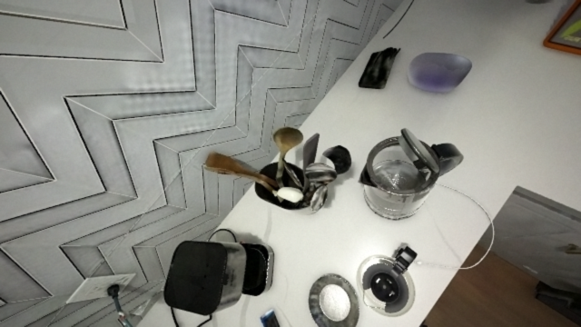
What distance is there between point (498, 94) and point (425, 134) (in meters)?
0.23

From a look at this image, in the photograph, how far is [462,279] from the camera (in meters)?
1.11

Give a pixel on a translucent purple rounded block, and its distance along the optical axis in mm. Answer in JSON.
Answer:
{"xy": [439, 74], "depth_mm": 578}

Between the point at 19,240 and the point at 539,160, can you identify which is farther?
the point at 539,160

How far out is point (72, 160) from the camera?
35.9 centimetres

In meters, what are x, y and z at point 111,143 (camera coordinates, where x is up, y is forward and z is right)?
(0.039, 0.388, -0.361)

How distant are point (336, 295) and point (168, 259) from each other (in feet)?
1.86

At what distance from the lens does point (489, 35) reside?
653 millimetres

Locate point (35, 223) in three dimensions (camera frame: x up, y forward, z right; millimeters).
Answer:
(-116, 370, -490)

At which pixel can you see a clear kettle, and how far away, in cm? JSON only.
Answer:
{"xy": [400, 183], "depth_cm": 50.9}

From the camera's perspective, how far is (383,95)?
715mm

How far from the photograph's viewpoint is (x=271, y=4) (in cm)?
46.8

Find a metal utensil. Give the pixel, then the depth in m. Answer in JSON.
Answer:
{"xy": [320, 202], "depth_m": 0.454}

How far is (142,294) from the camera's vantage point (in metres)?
0.67

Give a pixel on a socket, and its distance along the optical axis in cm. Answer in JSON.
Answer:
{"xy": [96, 283], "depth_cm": 51.8}

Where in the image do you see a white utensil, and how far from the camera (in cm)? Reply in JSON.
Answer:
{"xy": [287, 194], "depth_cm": 49.0}

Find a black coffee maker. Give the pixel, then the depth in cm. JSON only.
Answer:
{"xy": [231, 267], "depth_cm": 43.9}

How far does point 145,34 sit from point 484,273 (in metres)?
1.75

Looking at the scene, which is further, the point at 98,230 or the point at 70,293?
the point at 70,293

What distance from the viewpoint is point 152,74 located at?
1.236 ft

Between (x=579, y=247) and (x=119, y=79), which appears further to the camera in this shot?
(x=579, y=247)

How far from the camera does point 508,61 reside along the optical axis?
1.969 feet

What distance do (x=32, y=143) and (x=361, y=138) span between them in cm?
77.1
